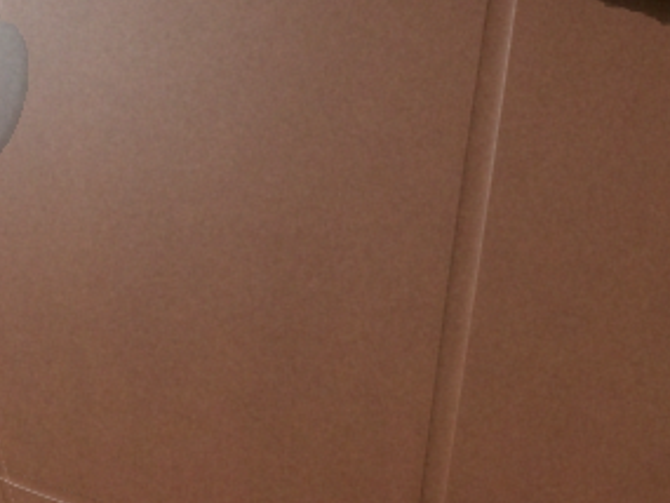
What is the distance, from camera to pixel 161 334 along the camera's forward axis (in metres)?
0.130

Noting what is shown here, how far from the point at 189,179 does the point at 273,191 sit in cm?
2.2

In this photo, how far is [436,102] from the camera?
10.9cm

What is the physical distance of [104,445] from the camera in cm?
13.9

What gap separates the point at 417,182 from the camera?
0.366 ft

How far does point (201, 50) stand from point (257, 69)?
1.6 cm

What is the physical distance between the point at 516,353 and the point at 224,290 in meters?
0.069

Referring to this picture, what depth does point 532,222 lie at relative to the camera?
10.7 cm

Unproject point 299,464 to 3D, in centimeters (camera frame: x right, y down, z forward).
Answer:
(-1.0, 5.2, 12.5)

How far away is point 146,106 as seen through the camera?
125mm

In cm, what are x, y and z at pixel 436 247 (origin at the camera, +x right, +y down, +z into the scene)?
(2.2, -0.1, 11.2)

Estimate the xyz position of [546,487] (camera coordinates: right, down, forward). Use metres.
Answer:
(0.050, 0.057, 0.111)

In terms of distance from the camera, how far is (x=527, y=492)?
113mm

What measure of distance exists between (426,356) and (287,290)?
1.37 inches

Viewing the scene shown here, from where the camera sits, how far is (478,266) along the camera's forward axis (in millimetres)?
110

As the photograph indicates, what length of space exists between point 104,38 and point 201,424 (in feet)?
0.340

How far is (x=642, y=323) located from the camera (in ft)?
0.337
